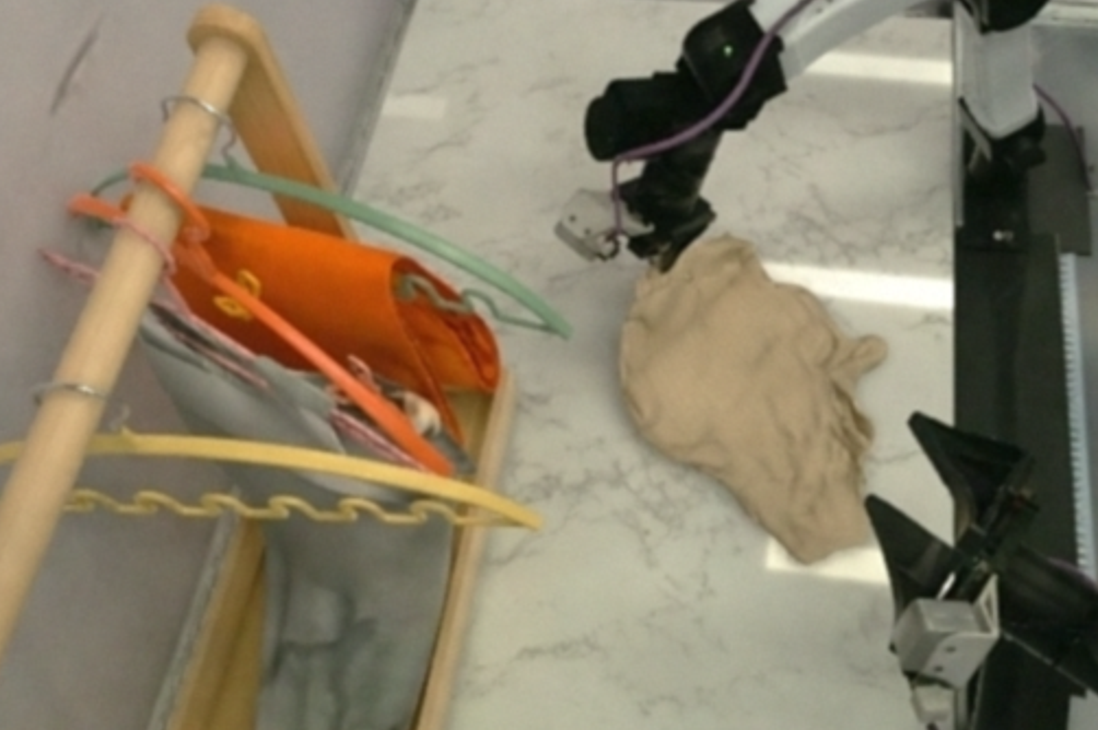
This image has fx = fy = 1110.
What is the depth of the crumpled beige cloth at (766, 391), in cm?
111.4
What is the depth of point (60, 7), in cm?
82.6
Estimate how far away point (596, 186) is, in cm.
132.4
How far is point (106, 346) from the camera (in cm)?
59.0
